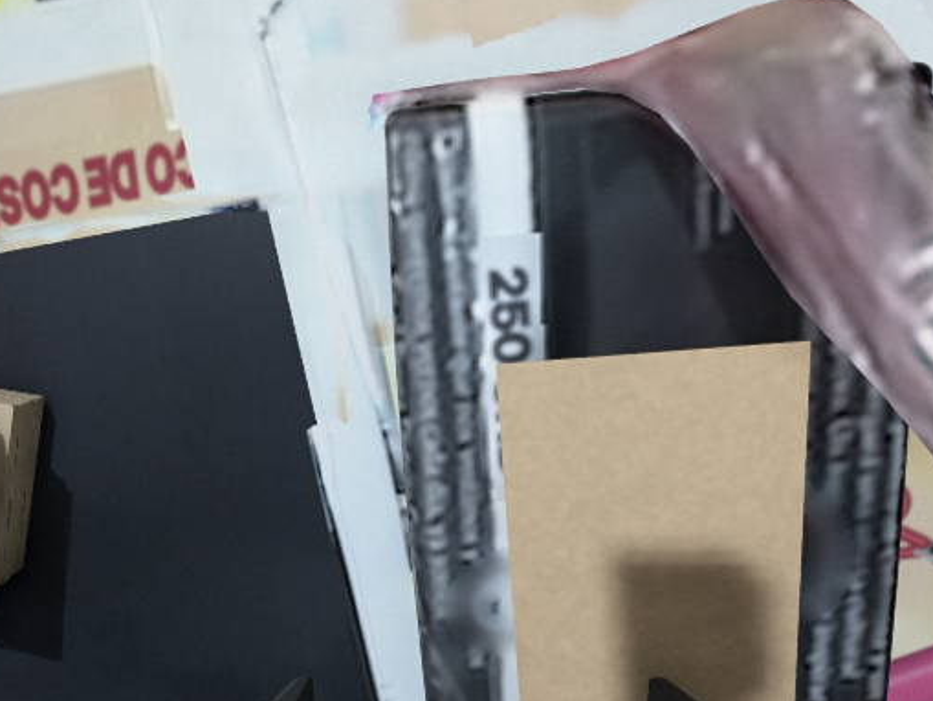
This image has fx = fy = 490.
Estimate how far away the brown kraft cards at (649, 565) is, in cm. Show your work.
Physical size ≈ 6.3 cm
Edges: (509, 575), (800, 555)
Apparent size = √((800 - 509)² + (575 - 555)²) = 292 px
Distance = focal length × physical size / apparent size = 490 × 6.3 / 292 = 10.6 cm
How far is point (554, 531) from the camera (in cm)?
10.9
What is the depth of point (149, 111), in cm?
15.6
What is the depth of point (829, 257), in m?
0.081
